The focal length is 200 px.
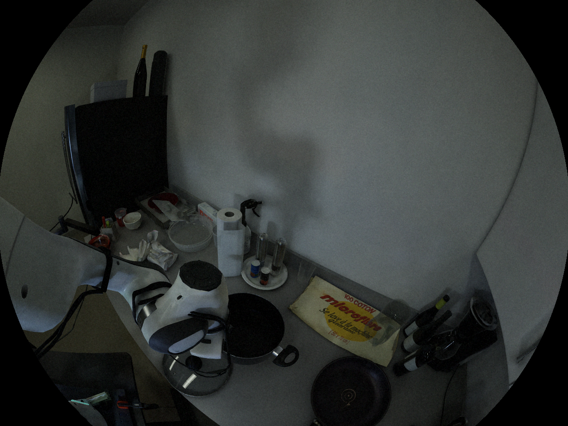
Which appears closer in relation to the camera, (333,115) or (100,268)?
(100,268)

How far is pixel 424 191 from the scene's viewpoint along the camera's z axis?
559mm

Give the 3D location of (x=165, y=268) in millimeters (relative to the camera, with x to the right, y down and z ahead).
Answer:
(-568, 267, 805)

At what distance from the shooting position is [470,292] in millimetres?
546

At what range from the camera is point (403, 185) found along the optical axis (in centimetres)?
59.5

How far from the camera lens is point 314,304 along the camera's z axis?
0.821 meters

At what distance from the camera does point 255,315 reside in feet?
2.184

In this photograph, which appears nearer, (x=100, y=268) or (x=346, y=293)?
(x=100, y=268)

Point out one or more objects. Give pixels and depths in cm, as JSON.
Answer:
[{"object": "transparent cylinder", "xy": [279, 243], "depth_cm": 83.2}, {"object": "dark frying pan", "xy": [361, 394], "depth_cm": 46.5}, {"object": "black pot", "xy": [250, 340], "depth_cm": 57.1}, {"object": "tall bottle", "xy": [141, 67], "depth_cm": 77.2}, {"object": "white paper towel roll", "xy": [229, 240], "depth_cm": 76.8}, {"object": "yellow printed cloth", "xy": [318, 302], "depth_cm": 83.1}]

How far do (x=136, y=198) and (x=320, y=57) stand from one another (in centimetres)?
135.8

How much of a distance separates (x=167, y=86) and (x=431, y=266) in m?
1.825

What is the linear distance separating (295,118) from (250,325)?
0.795 m

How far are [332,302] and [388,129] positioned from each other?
30.18 inches

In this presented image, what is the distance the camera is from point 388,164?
1.956 ft

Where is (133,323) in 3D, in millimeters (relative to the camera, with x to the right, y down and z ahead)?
(-607, 445, 545)

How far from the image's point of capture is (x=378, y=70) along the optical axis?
0.478 metres

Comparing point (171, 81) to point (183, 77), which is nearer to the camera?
point (183, 77)

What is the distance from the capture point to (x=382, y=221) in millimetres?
683
